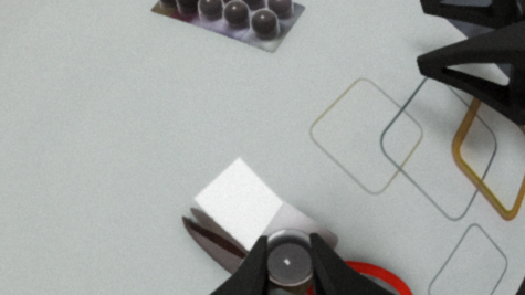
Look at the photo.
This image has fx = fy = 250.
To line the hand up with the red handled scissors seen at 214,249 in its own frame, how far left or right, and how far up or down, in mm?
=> Left by 44 mm, down by 38 mm.
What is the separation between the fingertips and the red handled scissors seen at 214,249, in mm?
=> About 67 mm.
